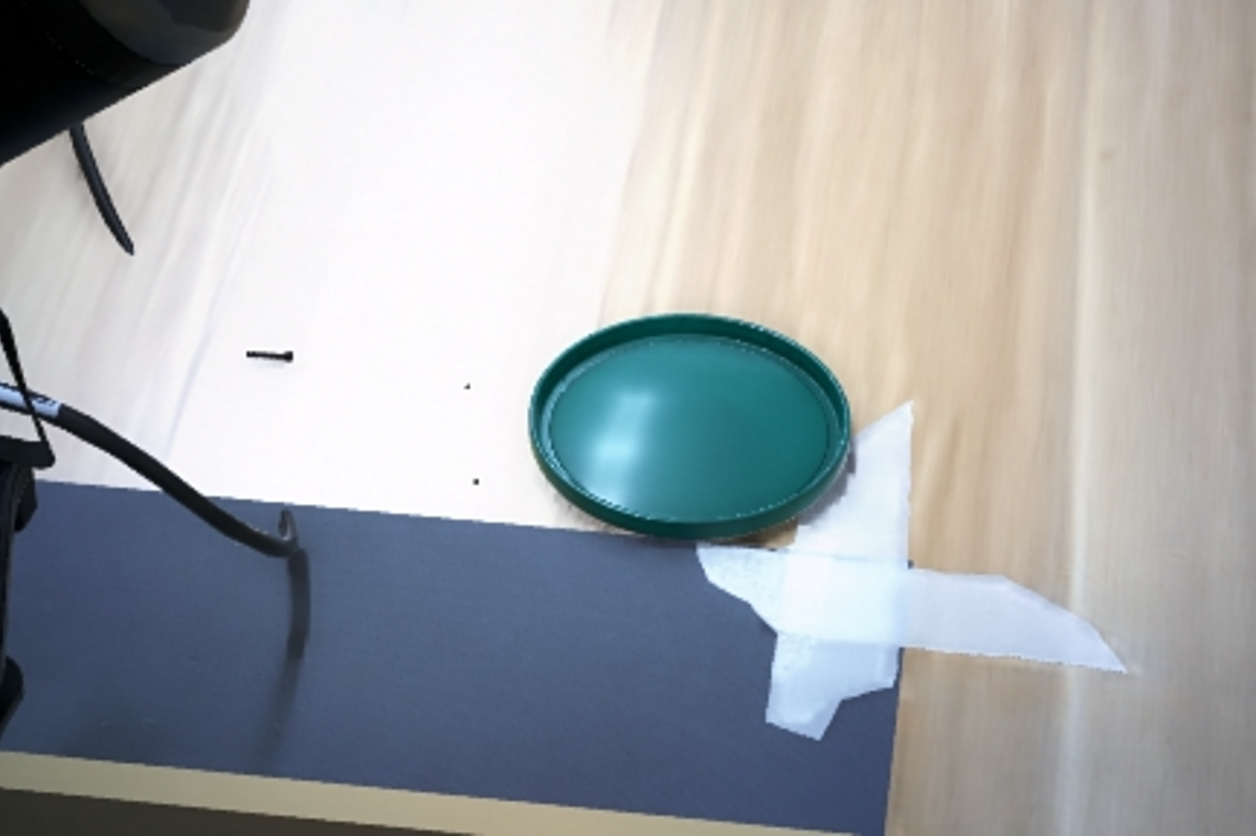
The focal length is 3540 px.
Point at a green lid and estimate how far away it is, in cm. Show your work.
Pixel: (732, 445)
Endpoints: (527, 426), (849, 426)
Size in pixels = 849 - 527 = 322 px
Actual size: about 8.9 cm
Distance = focal length * actual size / size in pixels = 3540 * 8.9 / 322 = 97.8 cm
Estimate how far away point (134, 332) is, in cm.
101.1
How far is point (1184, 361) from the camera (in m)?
1.01
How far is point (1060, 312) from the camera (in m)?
1.03
